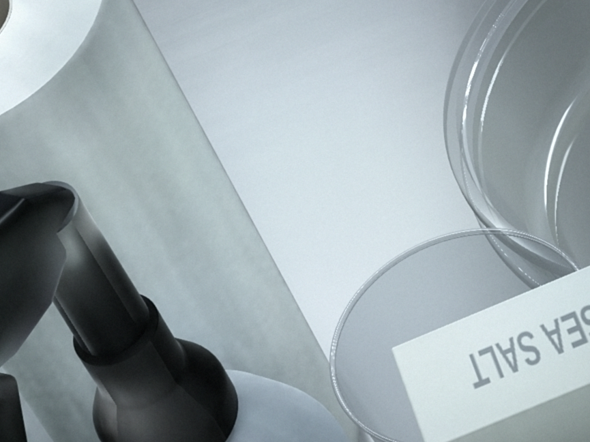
Operator: Please report the distance between the lens and the spot at x=350, y=168. Report lengths in mm.
Robot: 1243 mm
Operator: How much distance separates the camera from the spot at x=170, y=256 in mm?
Robot: 991 mm
Operator: dist the spot at x=415, y=147 to the spot at x=350, y=168 in mm?
Robot: 31 mm
Operator: Of the spot at x=51, y=359 and the spot at x=415, y=147, which lies nearer to the camera?
Robot: the spot at x=51, y=359
Operator: Judging from the image, how far is the spot at x=120, y=432 from the spot at x=338, y=166 in mm?
Robot: 334 mm
